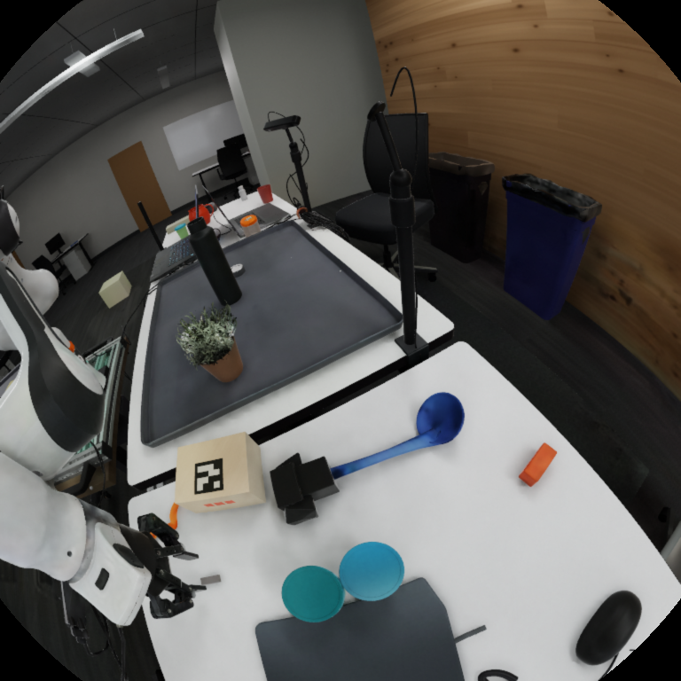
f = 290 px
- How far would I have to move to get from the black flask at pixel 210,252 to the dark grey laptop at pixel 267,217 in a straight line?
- 69.0cm
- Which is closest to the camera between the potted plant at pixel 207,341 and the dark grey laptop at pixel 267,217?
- the potted plant
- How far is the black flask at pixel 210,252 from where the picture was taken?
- 68.0cm
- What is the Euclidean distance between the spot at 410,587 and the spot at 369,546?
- 9.9cm
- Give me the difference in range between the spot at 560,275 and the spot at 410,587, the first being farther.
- 96.7cm
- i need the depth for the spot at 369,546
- 27.4cm
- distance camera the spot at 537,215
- 120.0cm
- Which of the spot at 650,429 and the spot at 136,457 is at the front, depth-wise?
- the spot at 136,457
